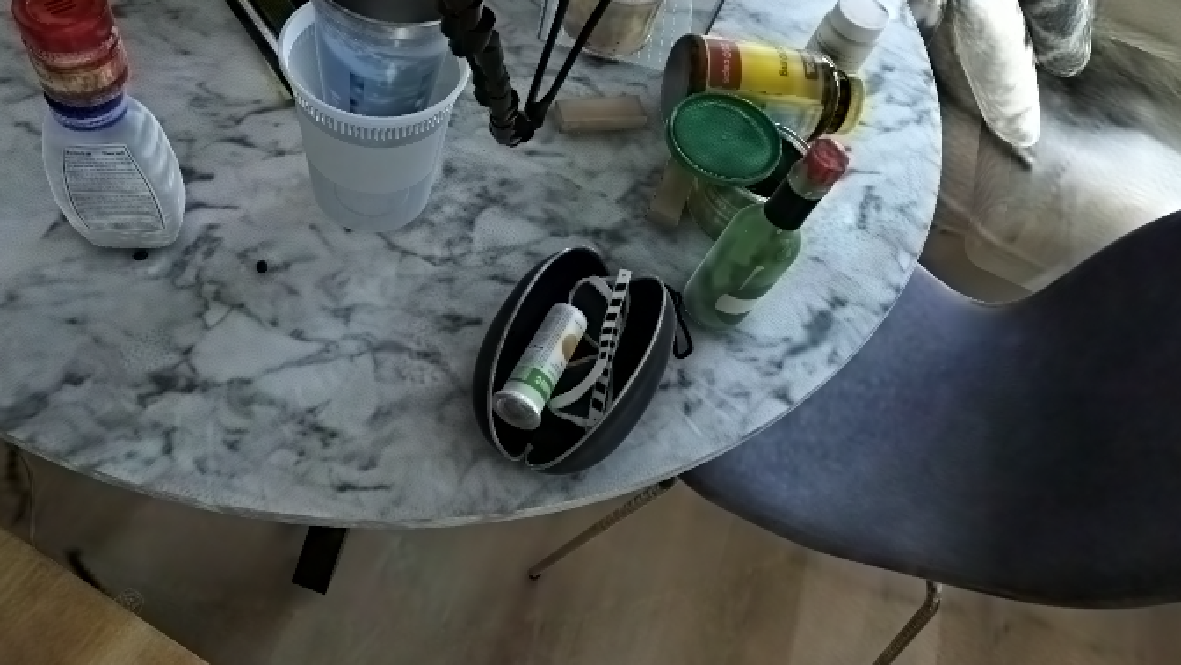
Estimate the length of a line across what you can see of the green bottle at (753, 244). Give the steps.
Physical size ≈ 4.8 cm
Endpoints: (729, 223), (785, 271)
Apparent size = √((785 − 729)² + (271 − 223)²) = 74 px
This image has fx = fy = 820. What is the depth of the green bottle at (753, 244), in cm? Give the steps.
Depth = focal length × physical size ÷ apparent size = 820 × 4.8 ÷ 74 = 53.2 cm
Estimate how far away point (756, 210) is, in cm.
52.9
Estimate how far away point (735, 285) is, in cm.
54.8
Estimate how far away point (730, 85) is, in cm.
64.3
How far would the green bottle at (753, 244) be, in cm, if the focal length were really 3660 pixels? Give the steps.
Depth = focal length × physical size ÷ apparent size = 3660 × 4.8 ÷ 74 = 237.4 cm
